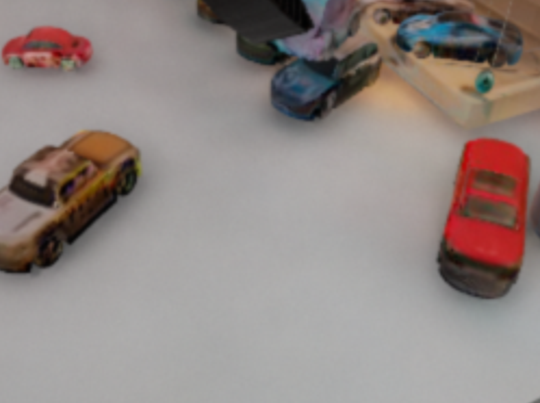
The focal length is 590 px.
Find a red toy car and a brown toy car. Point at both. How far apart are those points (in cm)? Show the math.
Red toy car: at (476, 217), depth: about 21.1 cm
Brown toy car: at (98, 170), depth: about 21.5 cm
Difference in the image plane: about 13.7 cm
Depth difference = 21.5 - 21.1 = 0.4 cm
Distance = sqrt(difference in the image plane^2 + depth difference^2) = sqrt(13.7^2 + 0.4^2) = 13.7 cm
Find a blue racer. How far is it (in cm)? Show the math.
Pixel: (441, 31)
Edge pixels: (438, 58), (442, 13)
Size in the image = sqrt((442 - 438)^2 + (58 - 13)^2) = 45 px
Physical size: about 2.4 cm
Depth = focal length * physical size / size in the image = 590 * 2.4 / 45 = 31.5 cm
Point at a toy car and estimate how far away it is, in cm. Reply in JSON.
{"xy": [339, 79], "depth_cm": 28.2}
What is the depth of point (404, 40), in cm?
30.4
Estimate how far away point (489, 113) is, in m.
0.285
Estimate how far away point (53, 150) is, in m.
0.211
